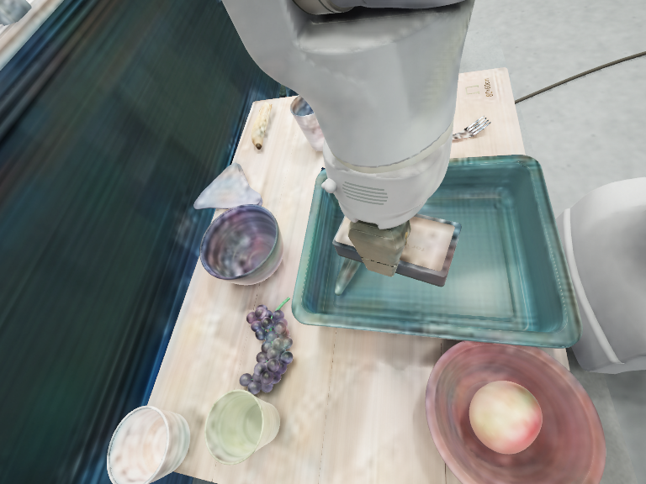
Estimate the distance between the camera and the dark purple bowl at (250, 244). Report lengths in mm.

578mm

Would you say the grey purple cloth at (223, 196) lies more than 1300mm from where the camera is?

no

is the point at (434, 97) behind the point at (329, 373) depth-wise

no

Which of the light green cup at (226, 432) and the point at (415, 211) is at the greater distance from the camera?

the light green cup at (226, 432)

